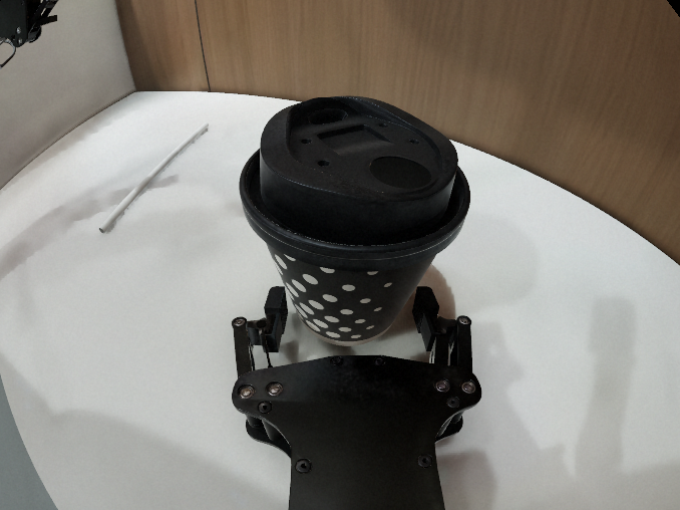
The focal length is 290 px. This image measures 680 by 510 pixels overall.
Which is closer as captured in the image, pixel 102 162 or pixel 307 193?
pixel 307 193

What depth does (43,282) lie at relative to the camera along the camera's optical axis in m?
0.17

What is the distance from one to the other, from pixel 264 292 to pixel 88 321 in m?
0.14

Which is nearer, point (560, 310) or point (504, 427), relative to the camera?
point (504, 427)

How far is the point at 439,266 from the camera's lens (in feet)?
0.64

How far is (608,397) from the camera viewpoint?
0.403 feet

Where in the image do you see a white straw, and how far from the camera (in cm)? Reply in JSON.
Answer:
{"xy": [137, 191], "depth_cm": 24.9}

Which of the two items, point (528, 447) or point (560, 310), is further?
point (560, 310)

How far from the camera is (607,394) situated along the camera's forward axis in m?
0.12

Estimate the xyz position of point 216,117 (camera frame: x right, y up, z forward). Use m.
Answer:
(-0.182, 0.205, 0.379)

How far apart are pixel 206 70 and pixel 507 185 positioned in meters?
0.55

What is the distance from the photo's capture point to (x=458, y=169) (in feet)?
0.36

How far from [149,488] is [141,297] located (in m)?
0.13

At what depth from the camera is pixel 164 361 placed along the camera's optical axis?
0.14 m

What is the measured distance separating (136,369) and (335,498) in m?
0.14

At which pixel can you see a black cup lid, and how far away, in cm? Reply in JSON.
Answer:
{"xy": [305, 159], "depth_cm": 9.2}

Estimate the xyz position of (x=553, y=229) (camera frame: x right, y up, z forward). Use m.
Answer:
(0.204, 0.027, 0.230)

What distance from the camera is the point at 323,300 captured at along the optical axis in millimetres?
113

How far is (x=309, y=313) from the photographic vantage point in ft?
0.43
